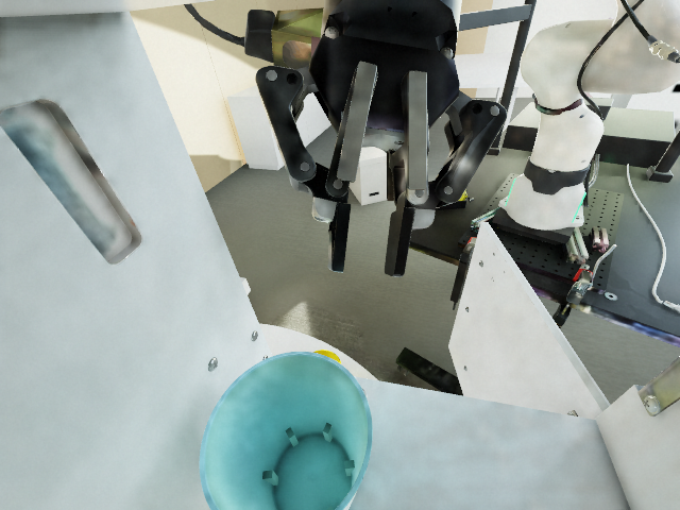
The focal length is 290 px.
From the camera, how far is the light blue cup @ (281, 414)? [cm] about 18.5 centimeters
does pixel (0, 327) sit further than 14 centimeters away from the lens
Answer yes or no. no
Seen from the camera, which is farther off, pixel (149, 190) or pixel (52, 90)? pixel (149, 190)
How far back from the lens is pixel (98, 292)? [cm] about 10.3 centimeters
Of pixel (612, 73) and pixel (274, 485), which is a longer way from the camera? pixel (612, 73)
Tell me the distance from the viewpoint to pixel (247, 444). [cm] about 16.4 centimeters
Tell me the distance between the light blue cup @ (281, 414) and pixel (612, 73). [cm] about 71.0 centimeters
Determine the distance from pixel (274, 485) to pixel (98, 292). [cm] about 15.9 centimeters
